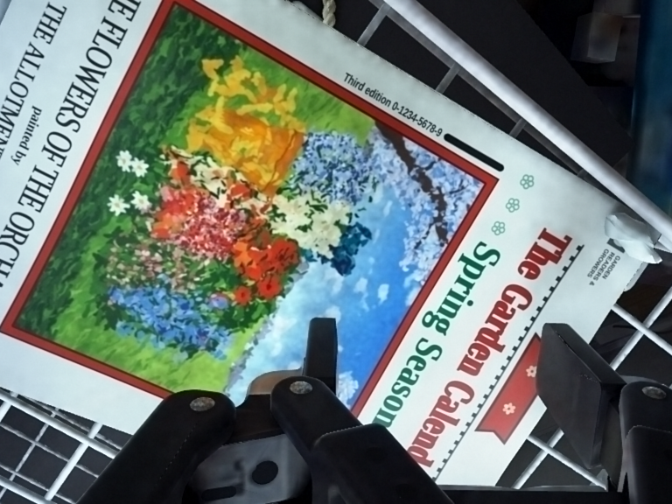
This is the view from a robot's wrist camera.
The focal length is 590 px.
> How far do you reckon the surface at (409, 15) is from the white wire shelf at (630, 233) in cm? Digits only.
9.0
> Find the distance between the white wire shelf at (630, 233) and the camera. [cm] Digits only.
17.0
> The surface at (429, 101) and the surface at (595, 392): distance in cm? Digits only.
8.8
> what depth is the surface at (256, 32) at
[cm] Digits only.
15.9
> Measure how far the surface at (256, 32) and the surface at (168, 139) are from each other. [cm] Digits only.
3.8
> What's the distance to the surface at (113, 52) from the camera position in cm? Digits only.
15.7
> How far is the surface at (113, 52) located from the surface at (514, 102) in cm? Digits only.
10.8
> Between the surface at (429, 101) and the surface at (595, 392), which is at greater depth?
surface at (429, 101)
